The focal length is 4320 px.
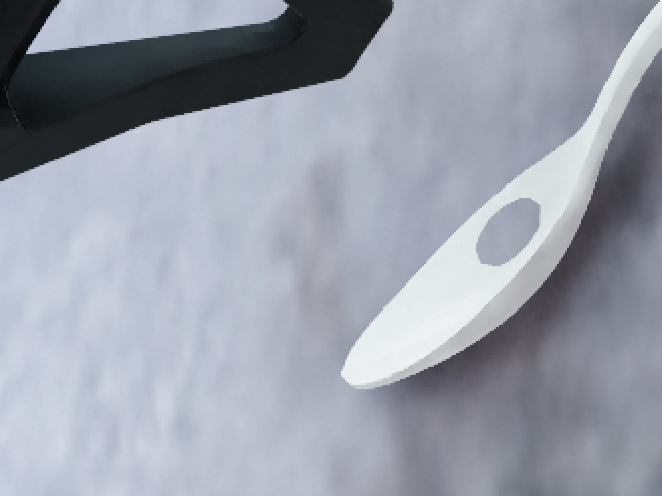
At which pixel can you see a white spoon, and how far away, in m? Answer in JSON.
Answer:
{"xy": [400, 347], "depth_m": 0.684}

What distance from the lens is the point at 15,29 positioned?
0.558 meters

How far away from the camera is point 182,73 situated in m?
0.596

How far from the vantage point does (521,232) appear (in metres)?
0.684

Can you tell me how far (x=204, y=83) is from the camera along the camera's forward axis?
60.1 centimetres

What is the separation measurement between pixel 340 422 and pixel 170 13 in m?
0.097

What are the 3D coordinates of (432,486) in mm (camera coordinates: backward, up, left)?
(-680, -38, -16)

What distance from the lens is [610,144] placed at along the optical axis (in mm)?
677

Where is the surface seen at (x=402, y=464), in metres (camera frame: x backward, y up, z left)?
(-0.686, -0.034, -0.011)

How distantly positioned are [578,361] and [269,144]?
88 millimetres

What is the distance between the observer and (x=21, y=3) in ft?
1.824

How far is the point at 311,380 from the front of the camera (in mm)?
706

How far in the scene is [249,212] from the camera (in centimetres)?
72.9
